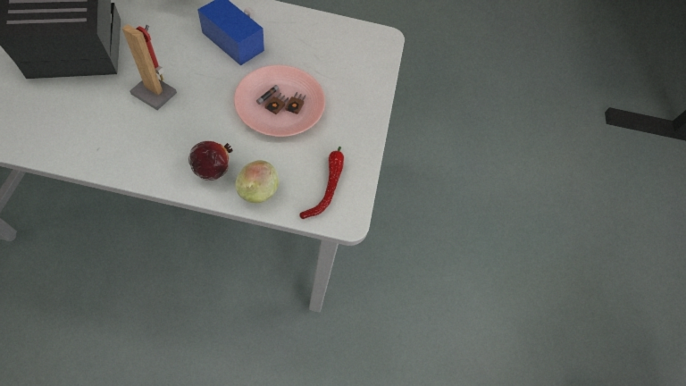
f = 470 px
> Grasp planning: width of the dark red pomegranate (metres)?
To grasp the dark red pomegranate, the gripper must open about 0.073 m.
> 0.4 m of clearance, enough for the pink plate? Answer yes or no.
Yes
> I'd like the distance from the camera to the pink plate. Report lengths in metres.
The range from the camera to the pink plate is 0.998 m.
